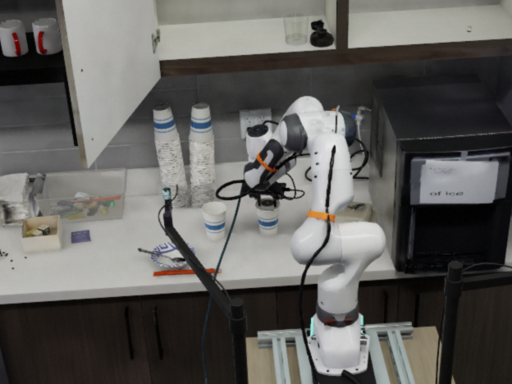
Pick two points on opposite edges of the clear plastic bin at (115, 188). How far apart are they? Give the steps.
Real size ≈ 31.9 cm
Edge pixels: (34, 199), (124, 193)
Apparent size = √((124 − 34)² + (199 − 193)²) = 90 px
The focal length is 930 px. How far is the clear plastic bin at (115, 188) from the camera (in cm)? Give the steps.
Distance = focal length × real size ÷ apparent size = 930 × 31.9 ÷ 90 = 329.6 cm
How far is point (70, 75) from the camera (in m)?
2.329
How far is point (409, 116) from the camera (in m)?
3.000
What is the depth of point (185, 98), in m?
3.363
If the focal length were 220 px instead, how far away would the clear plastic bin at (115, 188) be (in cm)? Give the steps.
Distance = focal length × real size ÷ apparent size = 220 × 31.9 ÷ 90 = 78.0 cm
